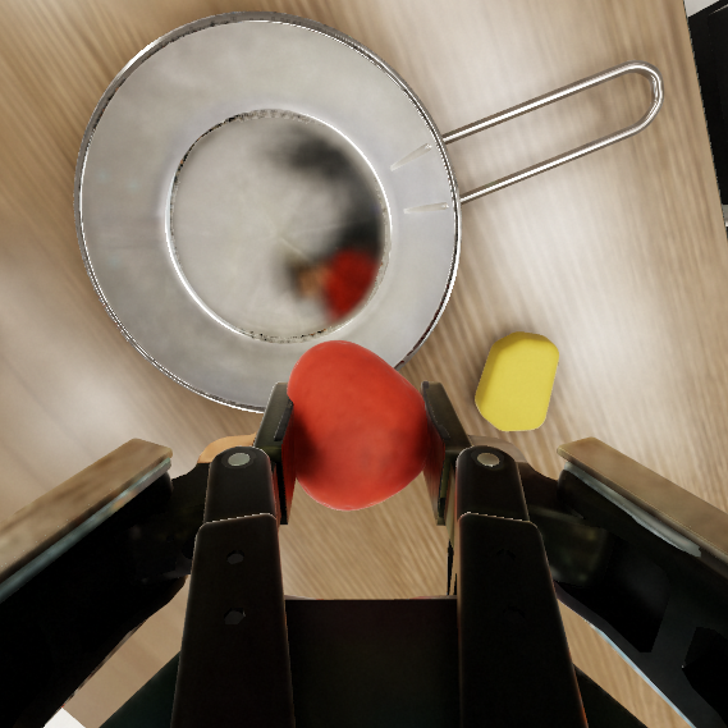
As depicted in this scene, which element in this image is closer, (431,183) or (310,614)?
(310,614)

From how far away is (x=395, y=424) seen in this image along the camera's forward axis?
4.28 inches

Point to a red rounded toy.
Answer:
(335, 403)

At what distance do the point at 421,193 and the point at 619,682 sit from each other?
32.4 cm

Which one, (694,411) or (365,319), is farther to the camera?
(694,411)

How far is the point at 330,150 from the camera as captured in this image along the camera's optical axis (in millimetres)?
169

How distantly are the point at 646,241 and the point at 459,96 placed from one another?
95 mm

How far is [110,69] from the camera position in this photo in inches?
6.25

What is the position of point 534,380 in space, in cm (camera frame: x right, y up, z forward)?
(7.1, -0.7, 19.0)

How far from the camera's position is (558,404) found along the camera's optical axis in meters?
0.21

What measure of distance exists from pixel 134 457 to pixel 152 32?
155 mm

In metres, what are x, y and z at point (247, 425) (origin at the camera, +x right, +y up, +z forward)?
(-0.057, -0.030, 0.216)

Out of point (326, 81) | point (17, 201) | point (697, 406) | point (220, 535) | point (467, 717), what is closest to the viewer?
point (467, 717)

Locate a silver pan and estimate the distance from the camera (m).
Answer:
(218,234), 0.180 m

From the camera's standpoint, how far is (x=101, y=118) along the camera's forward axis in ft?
0.47

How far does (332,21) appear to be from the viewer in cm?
15.4

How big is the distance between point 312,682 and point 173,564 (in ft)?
0.10

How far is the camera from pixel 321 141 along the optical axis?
0.549 feet

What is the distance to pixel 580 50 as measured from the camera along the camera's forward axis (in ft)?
0.52
